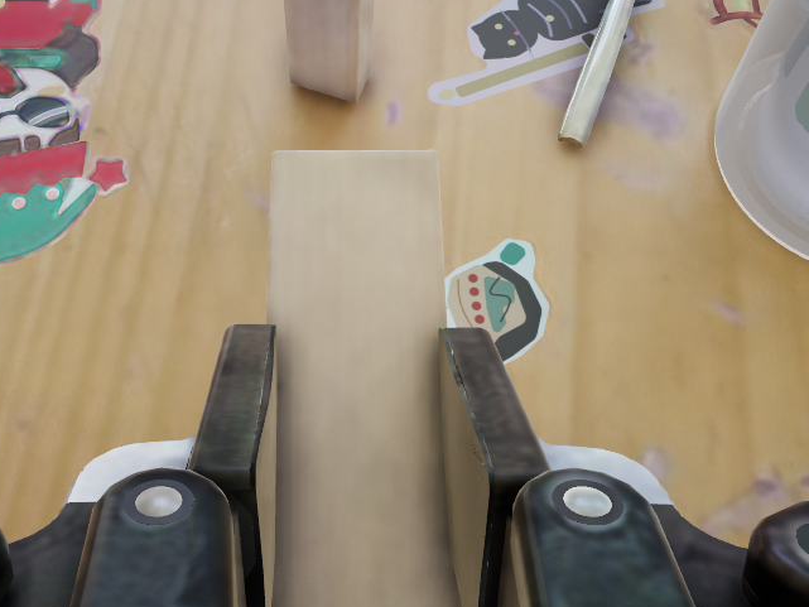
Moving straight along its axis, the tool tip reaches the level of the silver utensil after 19.9 centimeters.
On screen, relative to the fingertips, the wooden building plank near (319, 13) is higher.
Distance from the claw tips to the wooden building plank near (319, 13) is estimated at 17.0 centimeters.
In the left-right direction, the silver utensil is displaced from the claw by 9.5 centimeters to the right.
